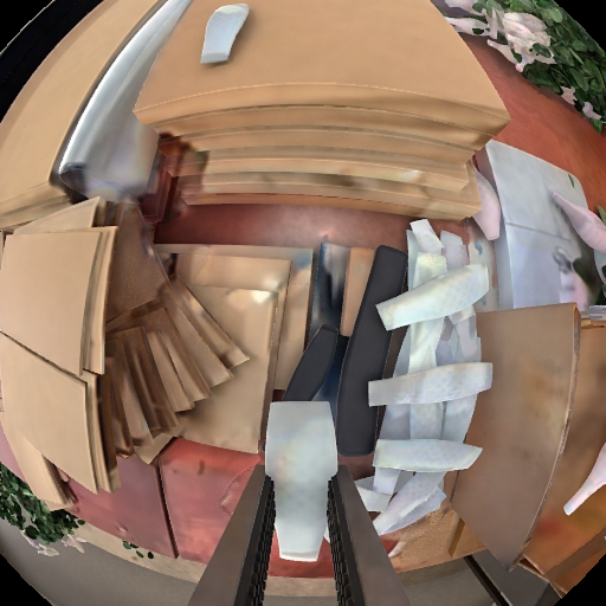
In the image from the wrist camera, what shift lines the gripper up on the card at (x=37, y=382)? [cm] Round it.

18 cm to the left, 2 cm up

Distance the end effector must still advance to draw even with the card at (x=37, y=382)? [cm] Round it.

3 cm

